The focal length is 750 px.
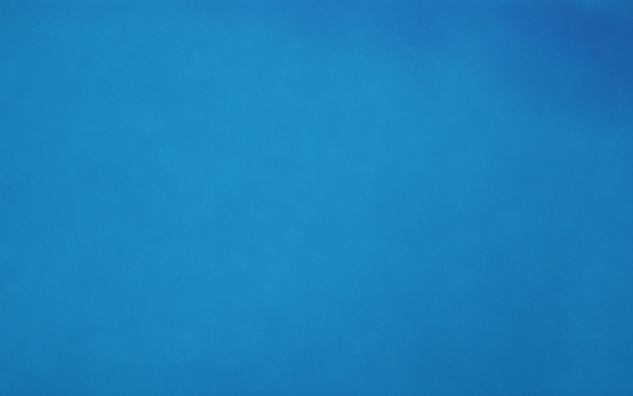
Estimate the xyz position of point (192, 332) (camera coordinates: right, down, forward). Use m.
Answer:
(-0.014, 0.016, 0.087)

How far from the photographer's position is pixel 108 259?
0.087 meters

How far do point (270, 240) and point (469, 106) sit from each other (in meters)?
0.027

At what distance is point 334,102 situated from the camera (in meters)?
0.086

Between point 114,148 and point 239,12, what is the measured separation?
21 millimetres

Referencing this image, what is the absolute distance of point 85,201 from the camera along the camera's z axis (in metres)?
0.086

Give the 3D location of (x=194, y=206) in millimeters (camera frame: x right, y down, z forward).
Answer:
(-14, 1, 87)

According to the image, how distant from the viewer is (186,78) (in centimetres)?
8.6

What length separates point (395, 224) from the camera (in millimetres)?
87

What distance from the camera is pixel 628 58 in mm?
86

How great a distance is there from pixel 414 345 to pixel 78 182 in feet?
0.141

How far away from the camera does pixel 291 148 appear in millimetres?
86

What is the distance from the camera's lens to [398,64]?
0.282 ft

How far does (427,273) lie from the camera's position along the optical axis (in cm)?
8.7

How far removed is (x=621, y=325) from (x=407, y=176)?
0.100 feet

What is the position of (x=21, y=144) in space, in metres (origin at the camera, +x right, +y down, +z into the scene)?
(-0.034, -0.006, 0.086)

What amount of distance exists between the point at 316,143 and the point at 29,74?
0.110 ft
